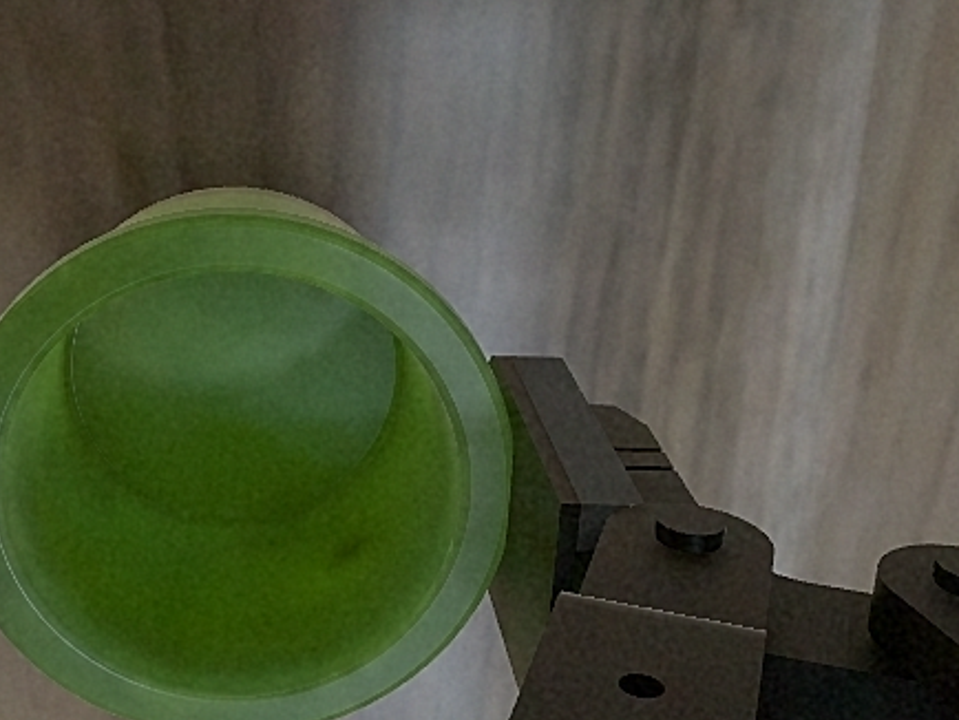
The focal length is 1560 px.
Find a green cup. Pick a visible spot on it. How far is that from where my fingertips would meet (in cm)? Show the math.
Where the fingertips would meet: at (231, 454), depth ≈ 15.4 cm
Green cup: at (180, 546), depth ≈ 17.0 cm
Ahead = object depth - fingertip depth = 17.0 - 15.4 = 1.6 cm
Right of the fingertips ≈ -0.6 cm
Down from the fingertips ≈ 1.2 cm
Distance = √(ahead² + right² + down²) = √(1.6² + (-0.6)² + 1.2²) = 2.1 cm
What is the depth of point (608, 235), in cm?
18.8
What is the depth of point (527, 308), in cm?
19.1
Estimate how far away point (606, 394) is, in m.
0.195
